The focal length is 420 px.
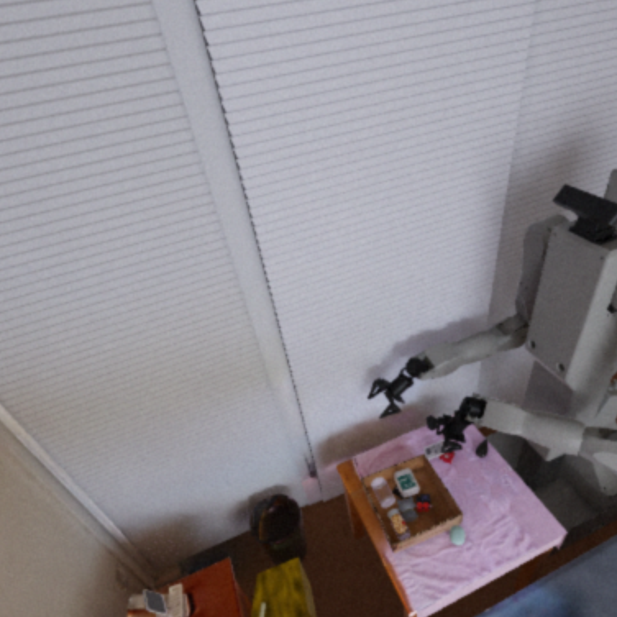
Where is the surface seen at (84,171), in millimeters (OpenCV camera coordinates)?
(-478, -280, 1015)

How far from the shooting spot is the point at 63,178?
1.008m

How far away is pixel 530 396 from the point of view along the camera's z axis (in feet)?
4.617

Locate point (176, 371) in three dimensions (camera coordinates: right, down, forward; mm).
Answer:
(-396, 226, 1342)

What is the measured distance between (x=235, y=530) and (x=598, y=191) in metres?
2.095

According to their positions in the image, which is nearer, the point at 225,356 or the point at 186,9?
the point at 186,9

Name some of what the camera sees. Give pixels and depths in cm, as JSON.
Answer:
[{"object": "brown cardboard box", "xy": [420, 466], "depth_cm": 142.7}]

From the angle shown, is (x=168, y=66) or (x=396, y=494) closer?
(x=168, y=66)

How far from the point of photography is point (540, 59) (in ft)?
3.993

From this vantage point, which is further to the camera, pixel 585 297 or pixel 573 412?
pixel 573 412

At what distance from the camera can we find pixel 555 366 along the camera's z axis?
1.169 metres

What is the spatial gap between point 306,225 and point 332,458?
1.087 m

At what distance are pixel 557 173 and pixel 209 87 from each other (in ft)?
3.858

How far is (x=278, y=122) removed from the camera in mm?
1062

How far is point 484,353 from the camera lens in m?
1.447

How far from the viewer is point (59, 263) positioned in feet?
3.573

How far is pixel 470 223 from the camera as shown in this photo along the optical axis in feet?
4.572

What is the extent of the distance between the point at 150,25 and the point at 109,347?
2.558 ft
